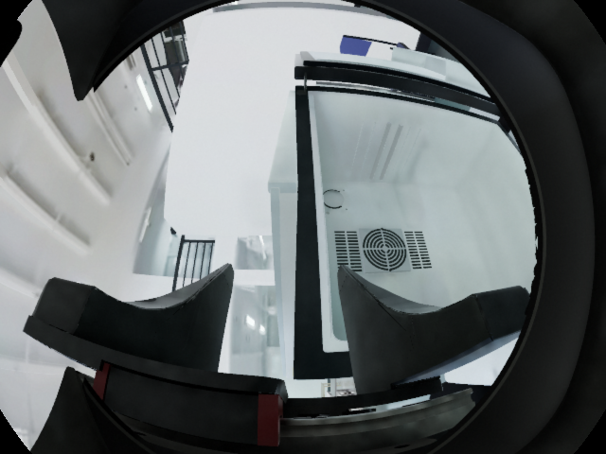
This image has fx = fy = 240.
Comparing distances from the fingertips to the spot at pixel (287,140) and to the spot at pixel (328,122), the shorter one belongs to the spot at pixel (287,140).
The spot at pixel (349,79) is positioned to the gripper's right.
The camera sees the spot at pixel (349,79) at a depth of 36 centimetres.
